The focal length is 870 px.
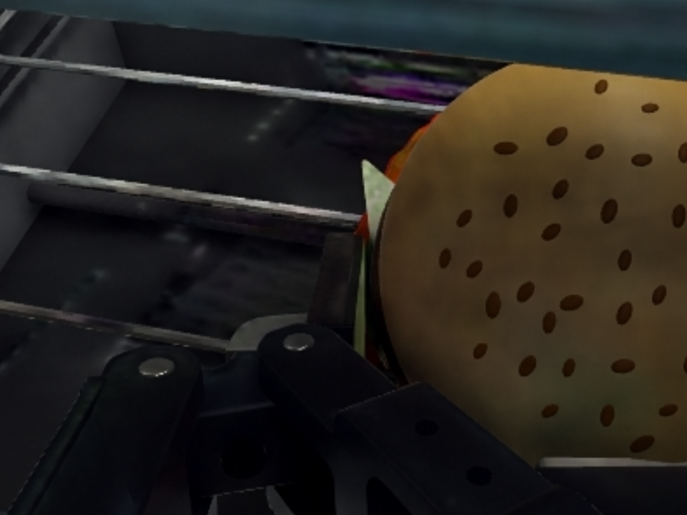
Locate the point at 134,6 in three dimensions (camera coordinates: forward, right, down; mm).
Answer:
(80, -19, -23)

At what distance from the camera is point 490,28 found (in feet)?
0.234

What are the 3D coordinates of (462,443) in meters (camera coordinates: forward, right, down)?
(0.092, 0.012, 0.019)

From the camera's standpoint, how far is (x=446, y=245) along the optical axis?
4.68 inches

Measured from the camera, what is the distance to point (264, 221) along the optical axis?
0.248m

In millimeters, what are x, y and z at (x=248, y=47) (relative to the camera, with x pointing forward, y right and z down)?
(288, -32, -70)

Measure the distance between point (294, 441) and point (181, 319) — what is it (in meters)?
0.128

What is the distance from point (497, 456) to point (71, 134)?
0.228 metres

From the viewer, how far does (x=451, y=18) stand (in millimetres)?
72

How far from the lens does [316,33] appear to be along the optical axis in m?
0.076

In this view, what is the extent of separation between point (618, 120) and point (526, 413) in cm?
4.2

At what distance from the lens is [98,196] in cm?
25.9

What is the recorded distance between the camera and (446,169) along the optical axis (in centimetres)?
12.1

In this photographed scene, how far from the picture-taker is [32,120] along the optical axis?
0.853 feet

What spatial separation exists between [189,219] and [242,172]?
1.25 inches

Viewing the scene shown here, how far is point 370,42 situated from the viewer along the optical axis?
2.98 inches
